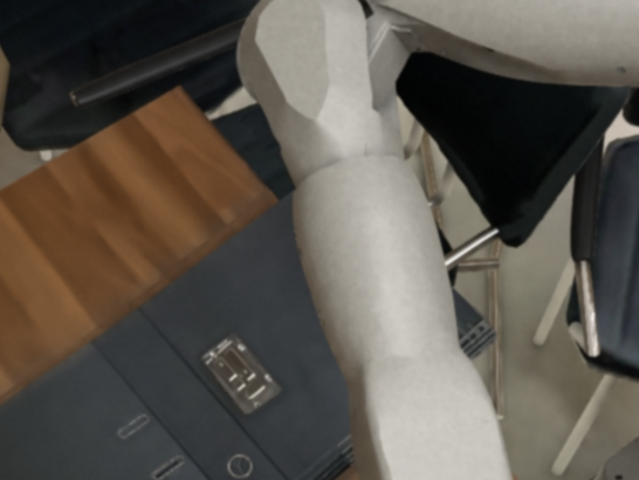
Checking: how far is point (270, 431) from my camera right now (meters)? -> 1.43 m.
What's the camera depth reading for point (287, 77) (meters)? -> 1.05 m.
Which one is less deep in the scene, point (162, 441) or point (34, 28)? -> Point (162, 441).
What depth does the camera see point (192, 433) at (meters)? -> 1.42 m.
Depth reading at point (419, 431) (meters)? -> 0.94 m.
